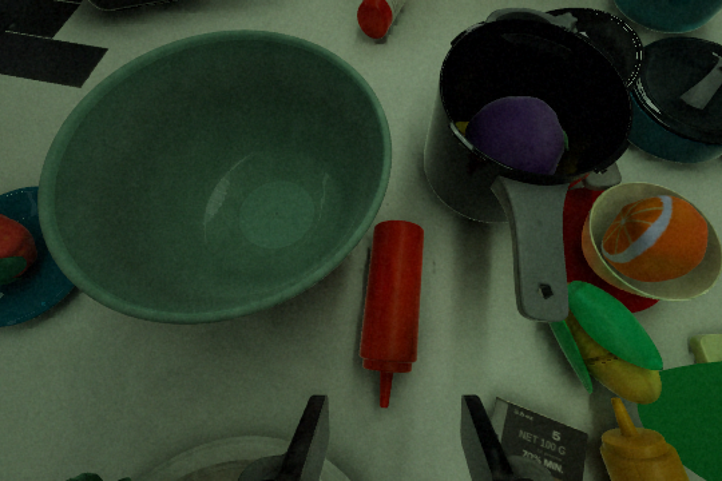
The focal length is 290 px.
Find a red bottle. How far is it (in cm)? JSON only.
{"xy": [387, 266], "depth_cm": 18.2}
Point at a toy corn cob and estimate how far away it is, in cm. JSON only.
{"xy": [609, 341], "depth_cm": 16.4}
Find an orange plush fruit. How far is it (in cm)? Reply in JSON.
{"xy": [650, 237], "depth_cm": 17.2}
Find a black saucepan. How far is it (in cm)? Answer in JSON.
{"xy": [594, 88], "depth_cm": 19.2}
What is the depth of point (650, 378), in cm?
16.4
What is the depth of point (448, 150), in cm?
17.5
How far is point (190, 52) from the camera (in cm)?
17.1
